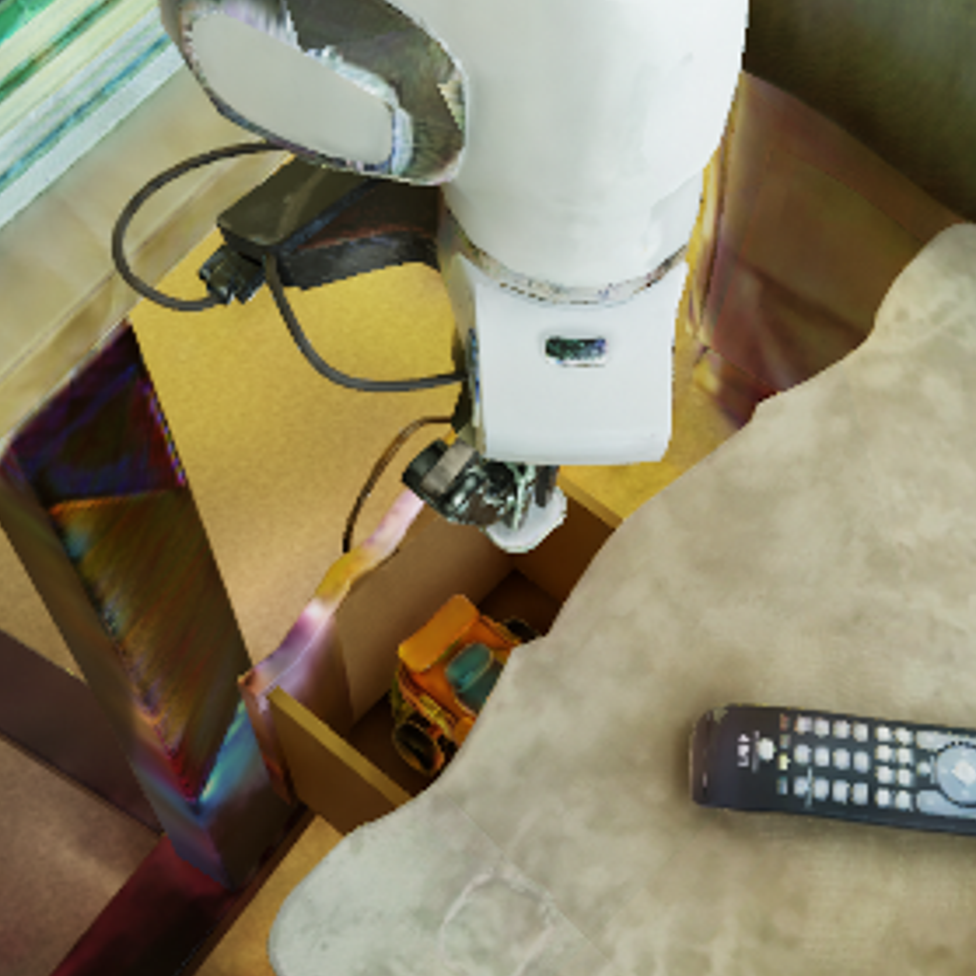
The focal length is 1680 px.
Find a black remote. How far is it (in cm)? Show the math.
Pixel: (732, 757)
Opposite edges: (938, 835), (951, 727)
Apparent size = √((951 - 938)² + (835 - 727)²) = 109 px
Physical size ≈ 4.7 cm
Depth = focal length · physical size / apparent size = 1680 · 4.7 / 109 = 72.4 cm
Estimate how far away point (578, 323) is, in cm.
55.5
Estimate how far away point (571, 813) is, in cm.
71.6
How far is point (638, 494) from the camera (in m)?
1.489
